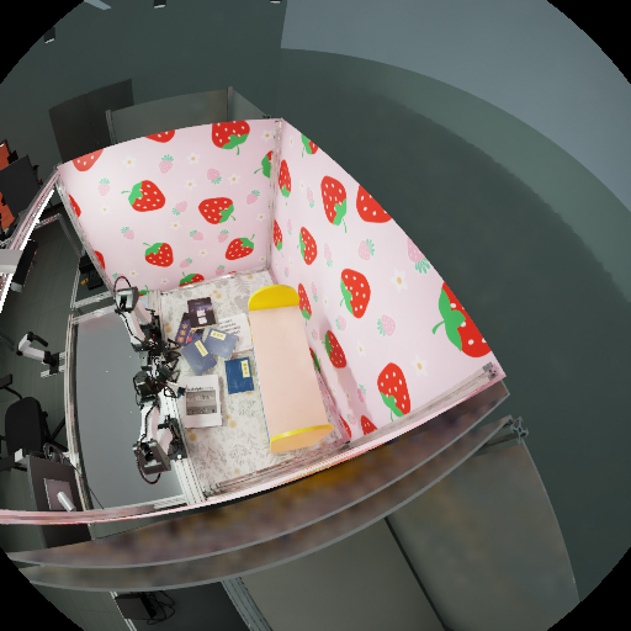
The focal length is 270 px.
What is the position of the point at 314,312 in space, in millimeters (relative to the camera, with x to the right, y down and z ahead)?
(-3, -14, 1242)

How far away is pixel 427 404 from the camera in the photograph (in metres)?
0.57

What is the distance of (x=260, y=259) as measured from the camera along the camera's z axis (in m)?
1.68

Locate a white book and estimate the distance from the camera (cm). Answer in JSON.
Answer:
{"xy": [226, 324], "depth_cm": 137.6}

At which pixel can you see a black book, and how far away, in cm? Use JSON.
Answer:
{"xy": [202, 317], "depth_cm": 138.3}

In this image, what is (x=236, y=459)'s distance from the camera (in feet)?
3.42

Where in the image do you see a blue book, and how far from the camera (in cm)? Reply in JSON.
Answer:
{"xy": [203, 359], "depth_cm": 125.9}

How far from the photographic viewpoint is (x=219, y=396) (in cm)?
119.3

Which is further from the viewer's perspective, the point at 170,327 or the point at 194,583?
the point at 170,327

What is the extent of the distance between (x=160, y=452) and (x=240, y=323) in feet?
2.68

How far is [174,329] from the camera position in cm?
134.7

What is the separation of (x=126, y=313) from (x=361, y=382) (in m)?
1.00

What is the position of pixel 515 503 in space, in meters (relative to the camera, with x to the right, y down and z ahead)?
(0.436, 0.409, 0.368)

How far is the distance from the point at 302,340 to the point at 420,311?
0.50 metres

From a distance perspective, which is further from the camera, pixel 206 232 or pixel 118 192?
pixel 206 232

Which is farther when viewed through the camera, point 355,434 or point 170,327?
point 170,327

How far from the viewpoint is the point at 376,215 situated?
2.110 feet

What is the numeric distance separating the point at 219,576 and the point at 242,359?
44.54 inches

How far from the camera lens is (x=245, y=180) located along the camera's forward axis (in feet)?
3.86

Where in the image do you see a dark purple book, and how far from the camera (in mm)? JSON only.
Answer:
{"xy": [187, 337], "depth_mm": 1324}

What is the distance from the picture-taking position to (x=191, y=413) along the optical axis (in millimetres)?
1088
